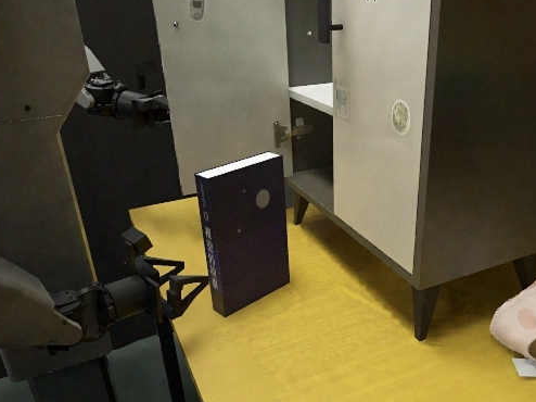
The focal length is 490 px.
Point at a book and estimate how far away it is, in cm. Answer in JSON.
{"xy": [227, 214], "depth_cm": 83.0}
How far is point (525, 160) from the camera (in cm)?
74.6
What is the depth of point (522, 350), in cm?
75.9
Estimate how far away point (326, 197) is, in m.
1.051
